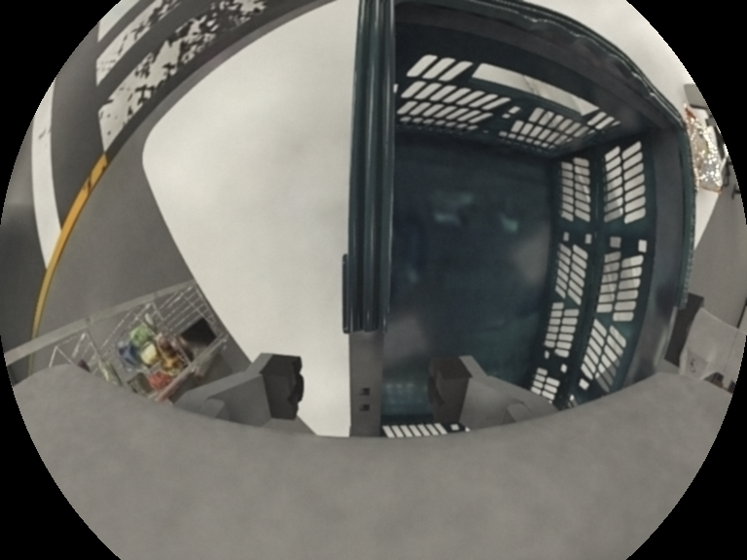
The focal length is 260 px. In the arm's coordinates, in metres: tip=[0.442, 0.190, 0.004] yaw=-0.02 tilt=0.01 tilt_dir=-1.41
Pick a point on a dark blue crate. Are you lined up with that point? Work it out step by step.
Dark blue crate: pixel (460, 239)
Spot straight below the gripper: (366, 357)
Gap right in the picture ≈ 0.082 m
Gap up in the picture ≈ 0.044 m
Picture right, in the arm's axes = (cos(yaw), sin(yaw)) = (cos(-0.02), sin(-0.02)) = (1.000, -0.020)
Picture up, in the arm's axes = (-sin(yaw), cos(yaw)) = (0.020, 1.000)
Move = gap right × picture right + gap up × picture up = 0.082 × (1.000, -0.020) + 0.044 × (0.020, 1.000) = (0.083, 0.042) m
New position = tip + move = (0.442, 0.190) + (0.083, 0.042) = (0.525, 0.232) m
Distance to move = √(0.083² + 0.042²) = 0.093 m
Lined up (within 0.02 m)? 0.093 ≥ 0.02, so no
